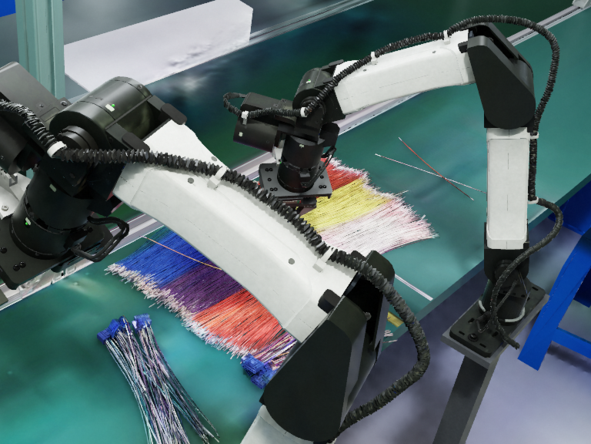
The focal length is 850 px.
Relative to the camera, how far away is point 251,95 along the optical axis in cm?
118.9

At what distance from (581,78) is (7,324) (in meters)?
1.505

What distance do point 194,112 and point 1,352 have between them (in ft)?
2.404

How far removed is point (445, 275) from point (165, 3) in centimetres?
112.3

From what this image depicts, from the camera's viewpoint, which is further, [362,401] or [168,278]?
[362,401]

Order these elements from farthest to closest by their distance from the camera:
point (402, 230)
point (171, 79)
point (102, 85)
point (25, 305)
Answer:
point (171, 79)
point (402, 230)
point (25, 305)
point (102, 85)

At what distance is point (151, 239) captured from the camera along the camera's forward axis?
54.17 inches

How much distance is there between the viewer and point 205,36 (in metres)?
1.995

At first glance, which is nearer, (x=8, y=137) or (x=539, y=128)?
(x=8, y=137)

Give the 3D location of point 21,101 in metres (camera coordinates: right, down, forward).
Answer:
(-0.209, -0.092, 0.643)

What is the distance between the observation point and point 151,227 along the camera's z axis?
4.601ft

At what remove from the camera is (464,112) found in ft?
6.127

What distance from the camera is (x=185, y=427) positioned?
1.083m

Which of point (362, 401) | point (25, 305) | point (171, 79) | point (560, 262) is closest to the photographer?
point (25, 305)

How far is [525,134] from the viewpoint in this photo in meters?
1.102

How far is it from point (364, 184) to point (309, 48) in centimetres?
58.0

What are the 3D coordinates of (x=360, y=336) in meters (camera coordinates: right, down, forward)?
(0.045, 0.080, 0.595)

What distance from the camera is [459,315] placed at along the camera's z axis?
242.6cm

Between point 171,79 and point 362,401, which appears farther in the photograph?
point 362,401

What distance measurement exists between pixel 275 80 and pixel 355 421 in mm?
1289

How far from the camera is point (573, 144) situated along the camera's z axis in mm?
1814

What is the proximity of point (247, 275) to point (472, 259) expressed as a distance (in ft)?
2.937

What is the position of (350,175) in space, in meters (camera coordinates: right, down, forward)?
(0.102, -0.087, 1.585)
